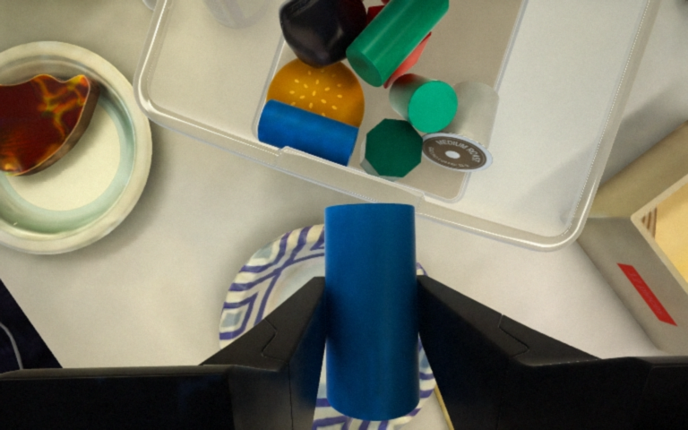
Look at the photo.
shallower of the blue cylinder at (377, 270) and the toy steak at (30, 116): blue cylinder
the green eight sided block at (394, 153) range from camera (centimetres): 21.0
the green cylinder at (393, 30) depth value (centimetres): 17.7
